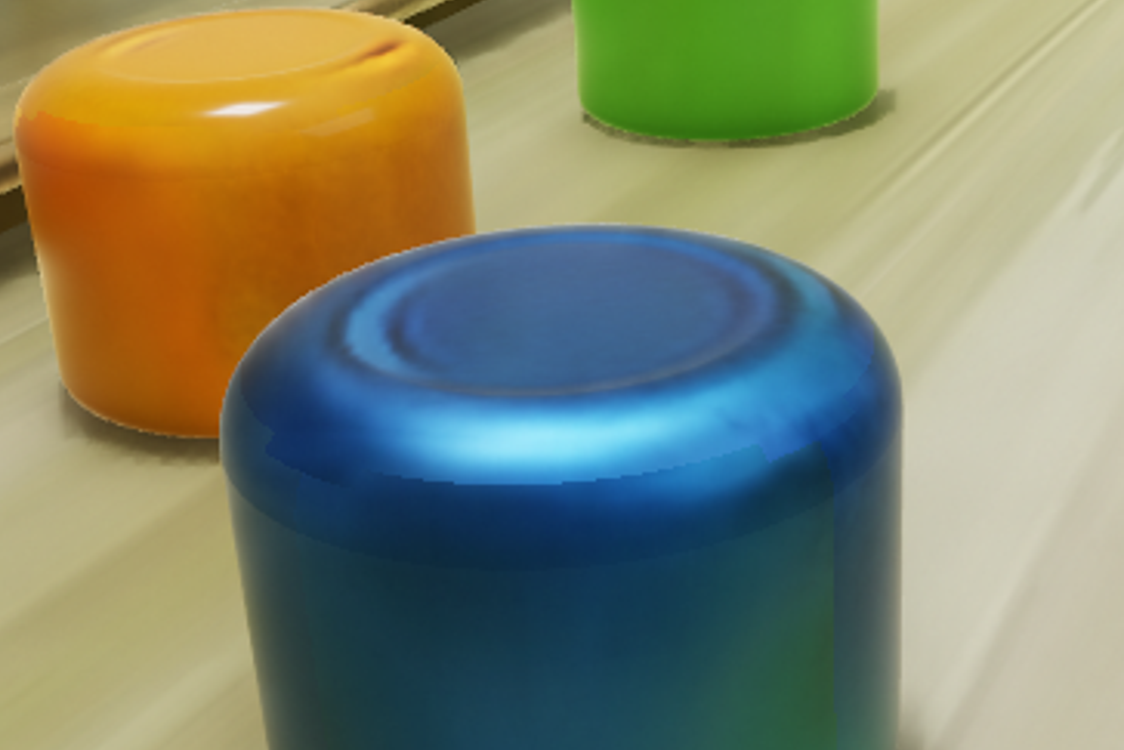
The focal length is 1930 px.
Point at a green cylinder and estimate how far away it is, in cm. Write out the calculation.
Pixel: (748, 81)
Edge pixels: (574, 40), (879, 25)
Span in the image = √((879 − 574)² + (40 − 25)²) = 305 px
Real span ≈ 5.0 cm
Depth = focal length × real span / span in the image = 1930 × 5.0 / 305 = 31.6 cm
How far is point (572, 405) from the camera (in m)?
0.128
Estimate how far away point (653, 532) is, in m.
0.125
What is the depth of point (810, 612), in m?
0.134
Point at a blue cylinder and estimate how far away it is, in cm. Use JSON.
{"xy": [619, 689], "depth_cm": 12.9}
